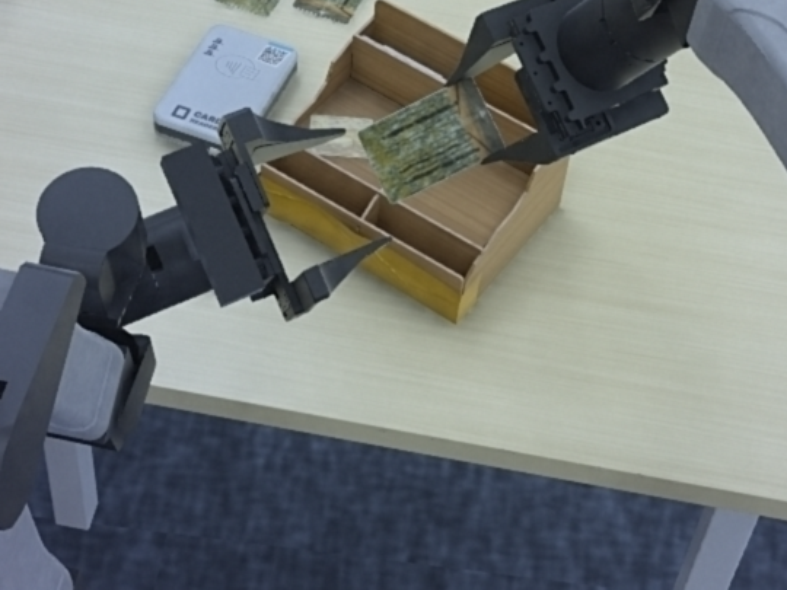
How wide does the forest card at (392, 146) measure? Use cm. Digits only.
5.4

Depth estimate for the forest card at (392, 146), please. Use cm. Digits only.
114.7

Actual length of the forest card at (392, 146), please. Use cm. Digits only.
8.6

